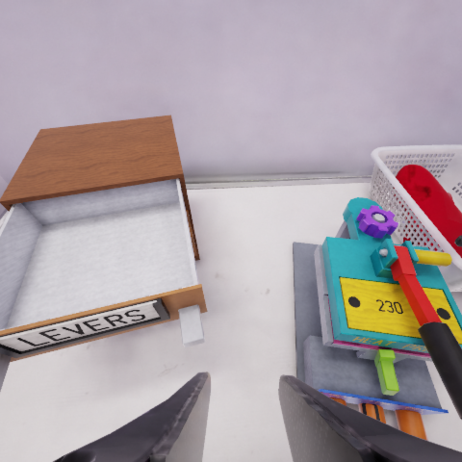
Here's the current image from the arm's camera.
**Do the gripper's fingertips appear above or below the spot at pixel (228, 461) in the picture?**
above

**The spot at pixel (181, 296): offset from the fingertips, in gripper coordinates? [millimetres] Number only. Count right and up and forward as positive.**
(-52, -35, 98)

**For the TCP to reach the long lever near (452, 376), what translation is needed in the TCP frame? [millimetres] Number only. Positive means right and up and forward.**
(159, -68, 47)

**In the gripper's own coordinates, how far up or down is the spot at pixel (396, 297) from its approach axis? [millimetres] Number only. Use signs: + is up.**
-71

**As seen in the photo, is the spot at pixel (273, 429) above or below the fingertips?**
below

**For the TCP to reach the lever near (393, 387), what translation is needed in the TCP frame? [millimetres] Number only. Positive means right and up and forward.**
(158, -139, 87)

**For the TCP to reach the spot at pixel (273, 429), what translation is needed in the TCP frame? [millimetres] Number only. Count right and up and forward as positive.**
(47, -248, 108)

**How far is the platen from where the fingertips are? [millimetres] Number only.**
201

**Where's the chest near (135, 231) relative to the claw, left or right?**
left

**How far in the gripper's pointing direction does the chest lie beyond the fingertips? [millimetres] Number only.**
219

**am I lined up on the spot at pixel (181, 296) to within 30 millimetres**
no

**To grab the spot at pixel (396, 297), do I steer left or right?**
right

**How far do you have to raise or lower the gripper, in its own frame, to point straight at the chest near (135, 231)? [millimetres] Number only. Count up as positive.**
-19

